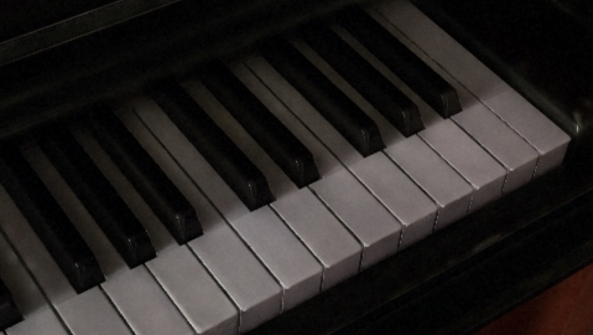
Tell me how far into the scene pixel column 399, row 77 sits, measured from the camera. About 624 millimetres.
Next: pixel column 504, row 320 or pixel column 202, row 183, which is closer to the camera? Pixel column 202, row 183 is the nearer one.
Checking: how far is pixel column 504, row 320 from pixel column 285, row 222? approx 756 millimetres
Does pixel column 74, row 123 lie beyond 1000 millimetres of the camera? No.
How far off is pixel column 202, row 183 from pixel column 74, row 123? Around 76 millimetres.
I want to know how far pixel column 575, row 164 is from the camera. Approximately 609 millimetres.
